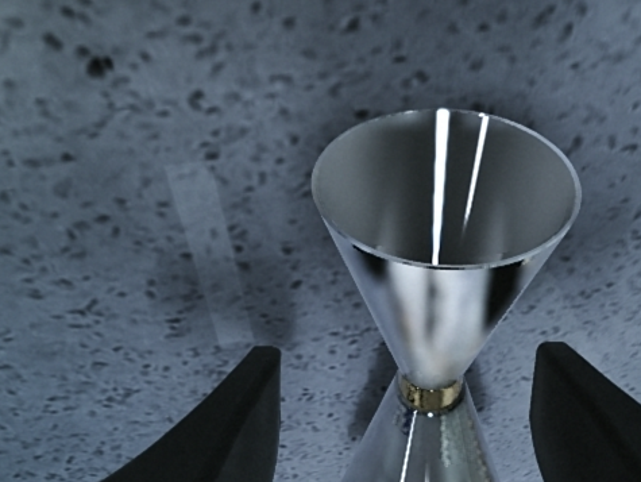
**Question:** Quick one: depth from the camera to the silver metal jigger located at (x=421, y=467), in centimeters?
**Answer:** 12.7 cm.

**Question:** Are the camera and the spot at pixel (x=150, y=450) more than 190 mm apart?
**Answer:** No.

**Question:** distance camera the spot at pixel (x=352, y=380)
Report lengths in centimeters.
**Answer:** 16.1 cm.

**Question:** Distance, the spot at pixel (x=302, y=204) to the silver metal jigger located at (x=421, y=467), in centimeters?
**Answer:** 6.3 cm.

